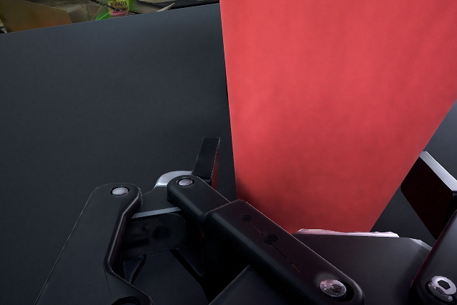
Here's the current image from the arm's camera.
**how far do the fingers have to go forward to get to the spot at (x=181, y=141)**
52 mm.

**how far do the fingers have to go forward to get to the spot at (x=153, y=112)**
80 mm.

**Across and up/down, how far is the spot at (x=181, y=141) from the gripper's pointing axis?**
Left by 72 mm; down by 17 mm.

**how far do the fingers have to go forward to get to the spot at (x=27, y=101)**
84 mm.

